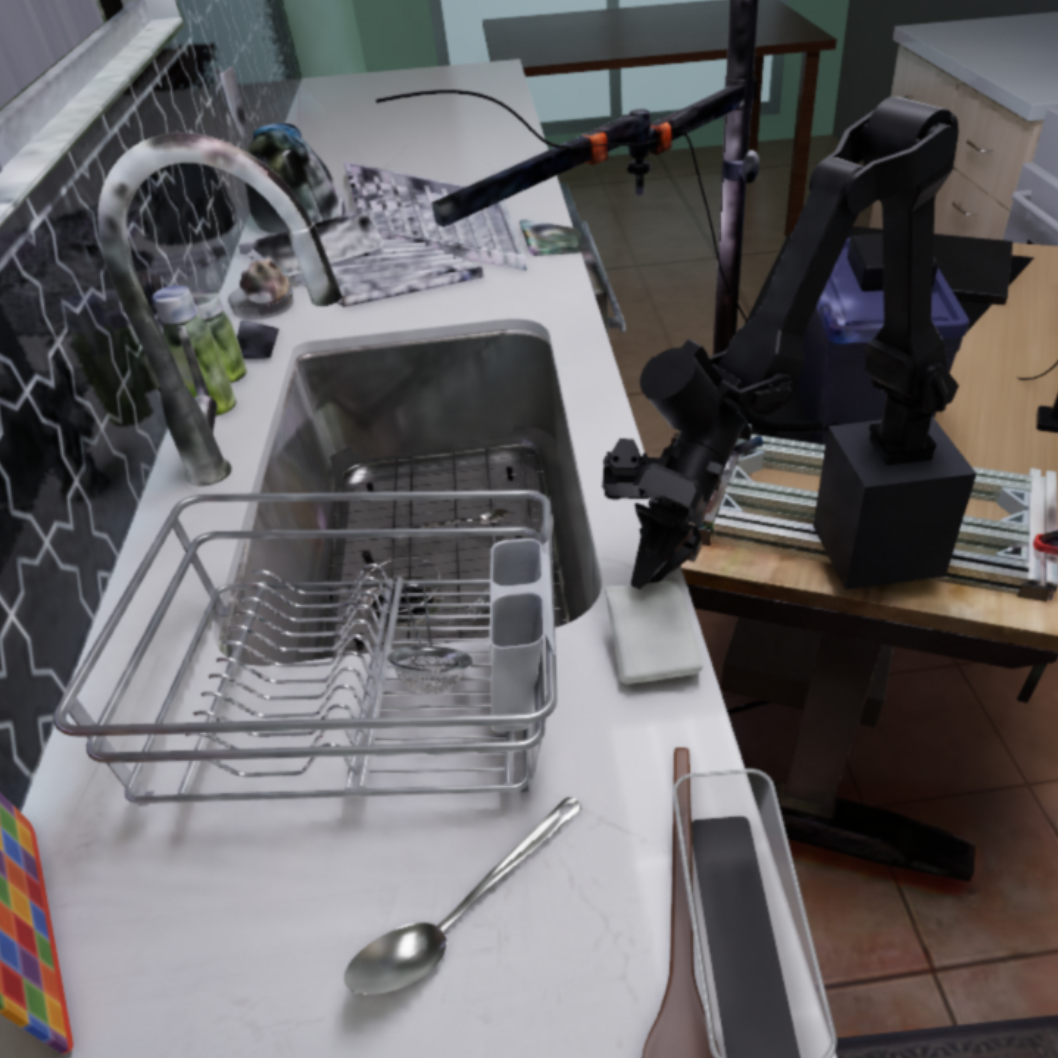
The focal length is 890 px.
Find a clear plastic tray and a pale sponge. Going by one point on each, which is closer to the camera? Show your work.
Clear plastic tray: pixel (755, 904), depth ≈ 69.2 cm
Pale sponge: pixel (640, 652), depth ≈ 84.6 cm
Compare the depths: 69.2 < 84.6
Answer: clear plastic tray
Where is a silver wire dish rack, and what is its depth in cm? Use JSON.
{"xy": [114, 761], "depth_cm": 68.7}
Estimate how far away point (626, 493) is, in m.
0.915
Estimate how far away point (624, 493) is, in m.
0.916
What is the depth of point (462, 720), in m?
0.670
